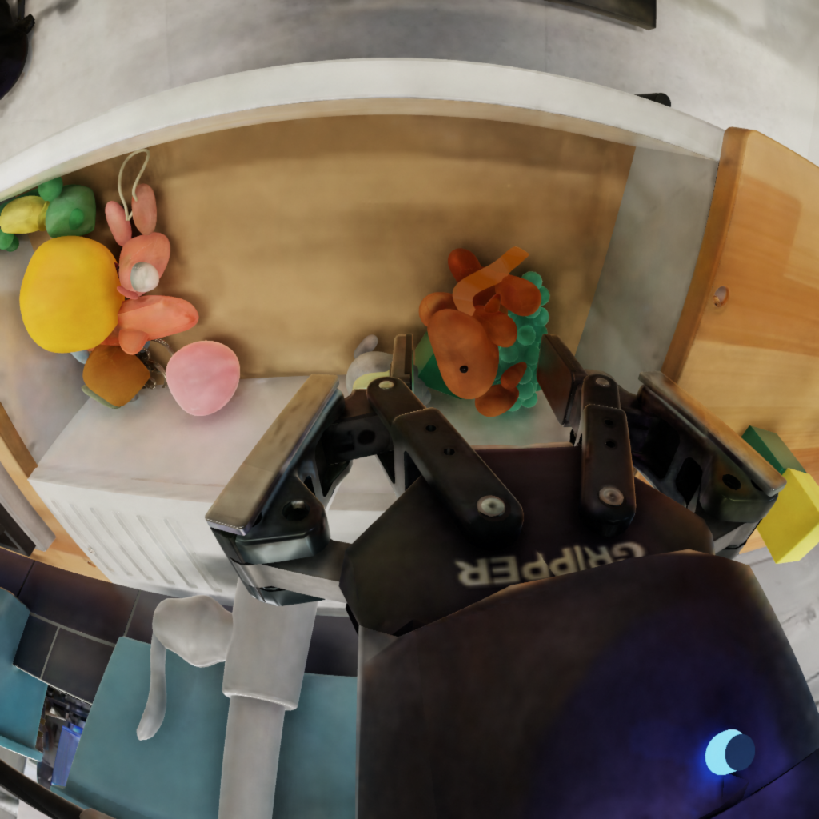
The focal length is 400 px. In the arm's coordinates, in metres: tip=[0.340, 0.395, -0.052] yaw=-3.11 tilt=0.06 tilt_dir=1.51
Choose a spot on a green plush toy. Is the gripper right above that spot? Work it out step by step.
Green plush toy: pixel (78, 213)
Going straight down, the gripper lands at: (470, 327)
Error right in the picture ≈ -0.185 m
Error up in the picture ≈ 0.078 m
Picture right, in the arm's axes = (cos(yaw), sin(yaw)) = (cos(-3.11), sin(-3.11)) = (-1.000, -0.032)
Picture up, in the arm's axes = (-sin(yaw), cos(yaw)) = (0.032, -1.000)
Move = error right × picture right + error up × picture up = -0.185 × (-1.000, -0.032) + 0.078 × (0.032, -1.000) = (0.187, -0.072) m
Goal = tip + move = (0.340, 0.395) + (0.187, -0.072) = (0.527, 0.323) m
Length of the move = √(0.187² + (-0.072)²) = 0.200 m
Lined up (within 0.02 m)? 0.200 ≥ 0.02, so no
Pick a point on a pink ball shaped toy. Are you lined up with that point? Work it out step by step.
Pink ball shaped toy: pixel (210, 376)
Going straight down, the gripper lands at: (470, 327)
Error right in the picture ≈ -0.131 m
Error up in the picture ≈ -0.020 m
Picture right, in the arm's axes = (cos(yaw), sin(yaw)) = (cos(-3.11), sin(-3.11)) = (-1.000, -0.032)
Picture up, in the arm's axes = (-sin(yaw), cos(yaw)) = (0.032, -1.000)
Move = error right × picture right + error up × picture up = -0.131 × (-1.000, -0.032) + (-0.020) × (0.032, -1.000) = (0.130, 0.024) m
Goal = tip + move = (0.340, 0.395) + (0.130, 0.024) = (0.470, 0.419) m
Length of the move = √(0.130² + 0.024²) = 0.132 m
Lined up (within 0.02 m)? 0.132 ≥ 0.02, so no
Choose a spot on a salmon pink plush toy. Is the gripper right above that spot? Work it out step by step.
Salmon pink plush toy: pixel (145, 261)
Going straight down, the gripper lands at: (470, 327)
Error right in the picture ≈ -0.155 m
Error up in the picture ≈ 0.044 m
Picture right, in the arm's axes = (cos(yaw), sin(yaw)) = (cos(-3.11), sin(-3.11)) = (-1.000, -0.032)
Picture up, in the arm's axes = (-sin(yaw), cos(yaw)) = (0.032, -1.000)
Move = error right × picture right + error up × picture up = -0.155 × (-1.000, -0.032) + 0.044 × (0.032, -1.000) = (0.156, -0.039) m
Goal = tip + move = (0.340, 0.395) + (0.156, -0.039) = (0.496, 0.356) m
Length of the move = √(0.156² + (-0.039)²) = 0.161 m
Lined up (within 0.02 m)? 0.161 ≥ 0.02, so no
